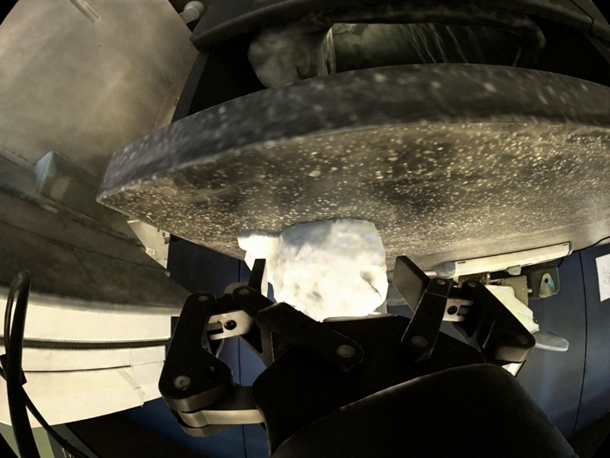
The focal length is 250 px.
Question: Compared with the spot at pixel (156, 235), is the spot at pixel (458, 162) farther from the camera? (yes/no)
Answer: no

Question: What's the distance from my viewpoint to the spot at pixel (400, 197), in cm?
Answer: ~13.2 cm

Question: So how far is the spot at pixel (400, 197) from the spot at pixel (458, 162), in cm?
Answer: ~4.1 cm

